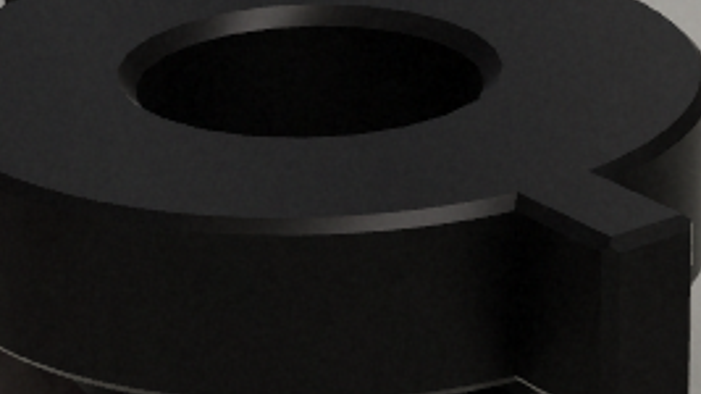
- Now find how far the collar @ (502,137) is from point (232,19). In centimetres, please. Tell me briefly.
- Looks like 3.9 centimetres.
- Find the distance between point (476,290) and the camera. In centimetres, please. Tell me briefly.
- About 26.8 centimetres.
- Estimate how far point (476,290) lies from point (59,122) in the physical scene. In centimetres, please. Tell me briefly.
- I'd say 3.9 centimetres.
